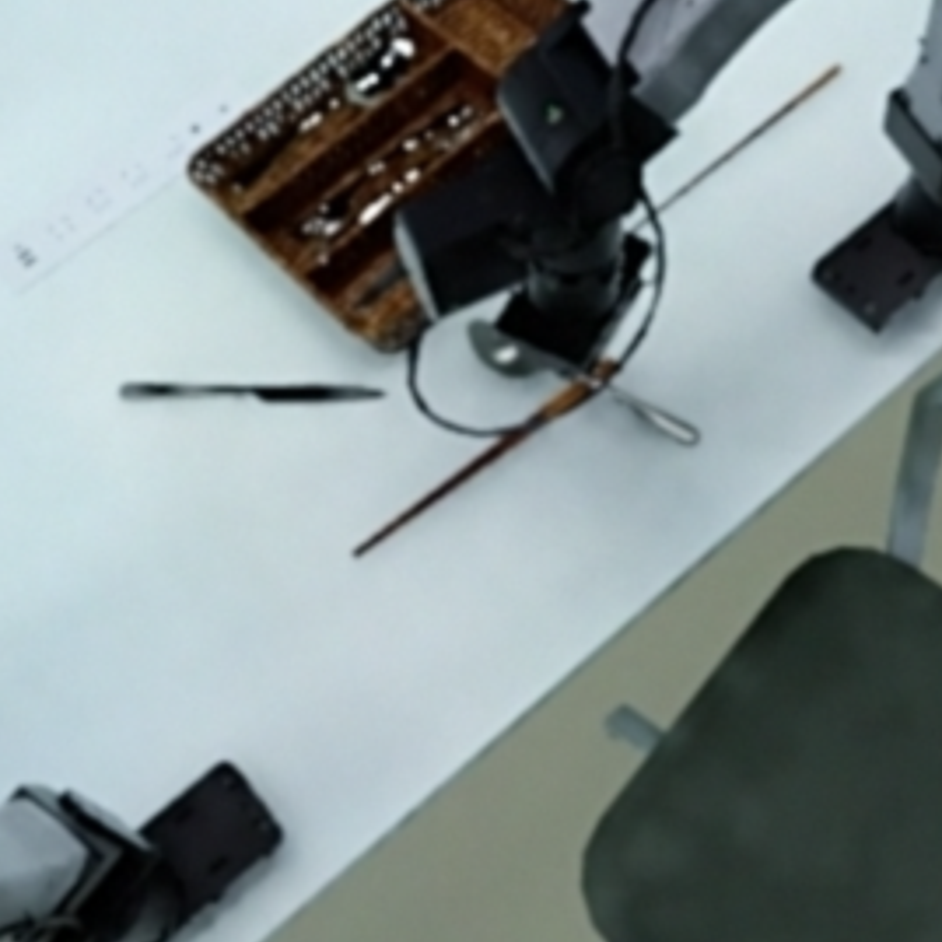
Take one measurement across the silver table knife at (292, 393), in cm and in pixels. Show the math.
Real size ≈ 21.7 cm
Opposite edges: (116, 393), (388, 393)
Size in the image = 388 − 116 = 272 px
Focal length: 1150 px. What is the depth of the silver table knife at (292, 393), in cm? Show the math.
Distance = focal length × real size / size in the image = 1150 × 21.7 / 272 = 91.7 cm
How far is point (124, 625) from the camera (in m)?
0.83
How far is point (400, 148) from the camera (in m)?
0.95
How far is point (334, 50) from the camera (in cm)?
96.3
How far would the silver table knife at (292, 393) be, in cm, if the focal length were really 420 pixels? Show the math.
Distance = focal length × real size / size in the image = 420 × 21.7 / 272 = 33.5 cm
